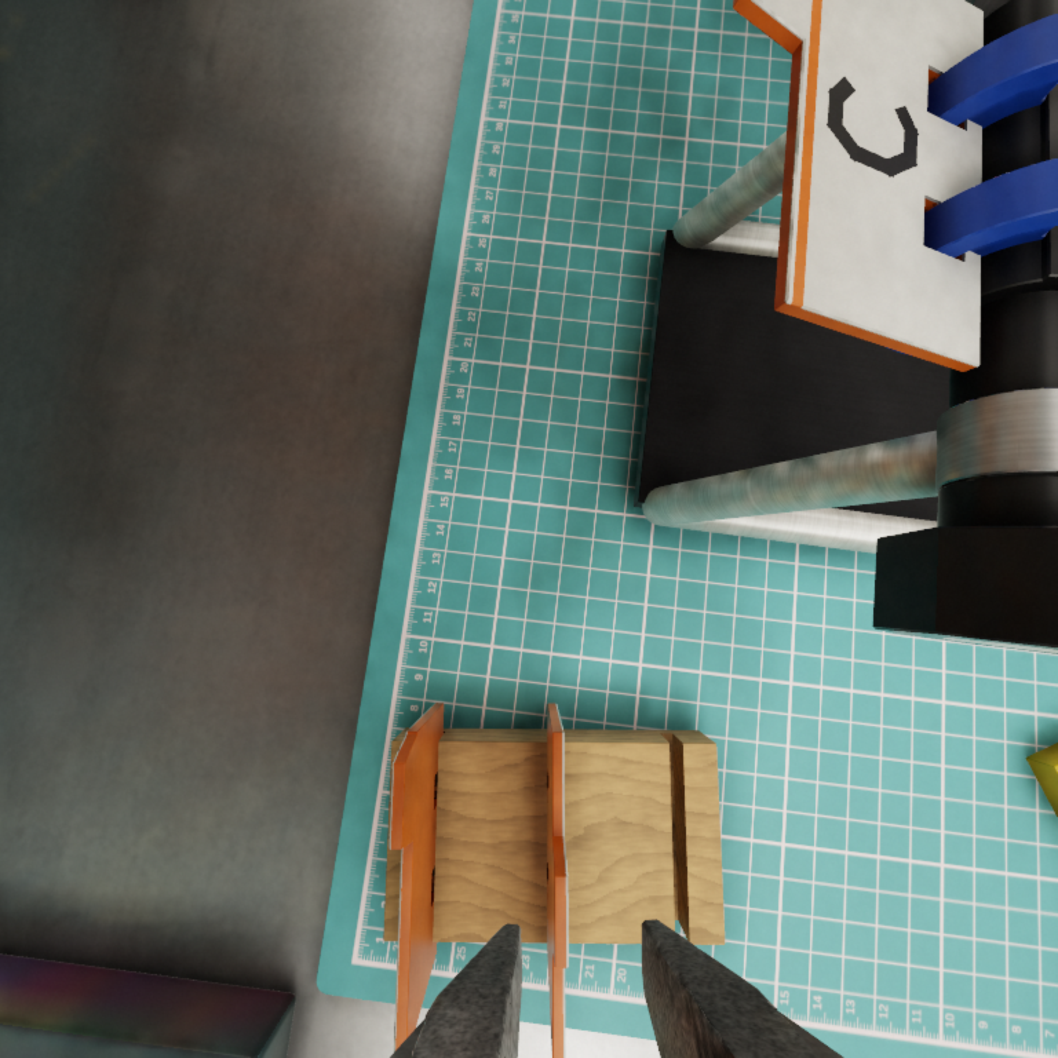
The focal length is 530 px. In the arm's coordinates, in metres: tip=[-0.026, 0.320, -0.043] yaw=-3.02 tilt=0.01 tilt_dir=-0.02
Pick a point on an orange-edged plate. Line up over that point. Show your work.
Orange-edged plate: at (416, 745)
Going straight down, the gripper lands at: (563, 842)
Error right in the image ≈ -0.037 m
Error up in the image ≈ 0.034 m
Image right, in the arm's axes = (cos(yaw), sin(yaw)) = (cos(-3.02), sin(-3.02)) = (-0.993, -0.121)
Image up, in the arm's axes = (-sin(yaw), cos(yaw)) = (0.121, -0.993)
Move = error right × image right + error up × image up = -0.037 × (-0.993, -0.121) + 0.034 × (0.121, -0.993) = (0.041, -0.029) m
Goal = tip + move = (-0.026, 0.320) + (0.041, -0.029) = (0.015, 0.291) m
Distance to move = √(0.041² + (-0.029)²) = 0.050 m
Already lined up (within 0.02 m)? 0.050 ≥ 0.02, so no
